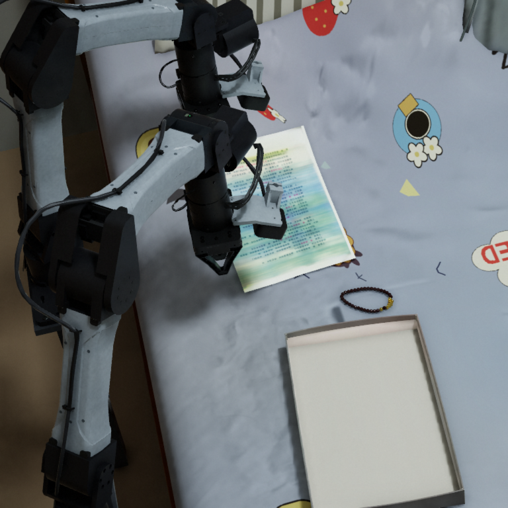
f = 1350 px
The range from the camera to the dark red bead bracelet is 1.96 metres.
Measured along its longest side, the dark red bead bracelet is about 0.07 metres.
